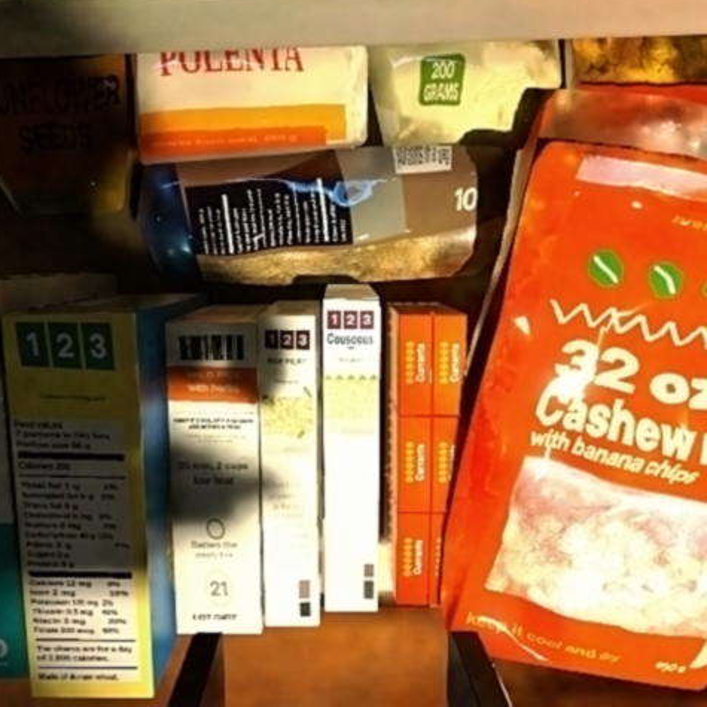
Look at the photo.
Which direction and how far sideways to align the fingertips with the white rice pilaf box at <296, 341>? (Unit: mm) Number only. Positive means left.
17

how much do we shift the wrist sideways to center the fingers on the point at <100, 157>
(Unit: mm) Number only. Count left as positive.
136

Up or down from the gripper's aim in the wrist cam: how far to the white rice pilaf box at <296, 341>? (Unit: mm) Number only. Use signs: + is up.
56

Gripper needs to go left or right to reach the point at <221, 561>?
left

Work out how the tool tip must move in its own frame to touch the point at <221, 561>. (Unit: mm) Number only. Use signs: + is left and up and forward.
(56, -57, 137)

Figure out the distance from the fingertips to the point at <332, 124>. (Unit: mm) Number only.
242

